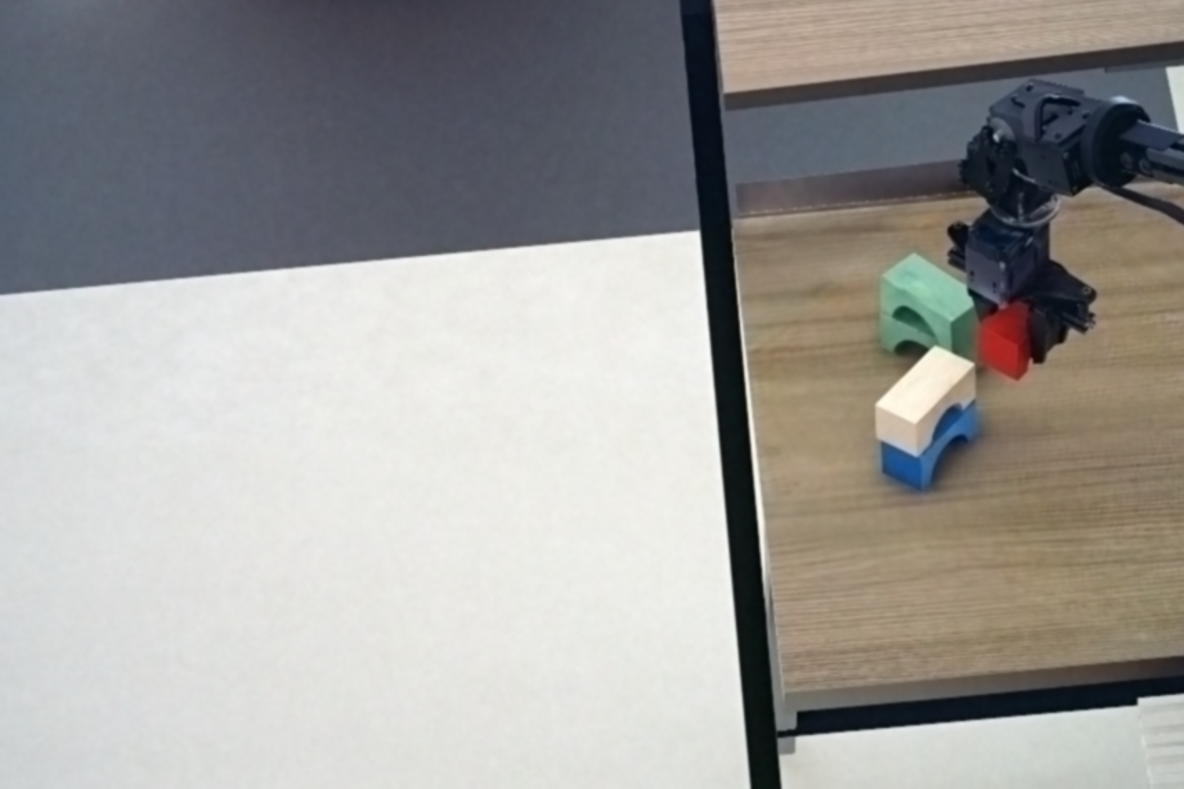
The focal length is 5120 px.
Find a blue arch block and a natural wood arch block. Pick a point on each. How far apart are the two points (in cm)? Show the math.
Blue arch block: pixel (962, 424), depth: about 307.1 cm
Natural wood arch block: pixel (941, 378), depth: about 304.9 cm
Gap across the image: about 3.1 cm
Depth gap = 307.1 - 304.9 = 2.2 cm
Total distance = sqrt(gap across the image^2 + depth gap^2) = sqrt(3.1^2 + 2.2^2) = 3.8 cm
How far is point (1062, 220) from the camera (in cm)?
322.6
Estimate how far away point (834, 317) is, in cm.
317.8
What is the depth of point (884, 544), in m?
3.03
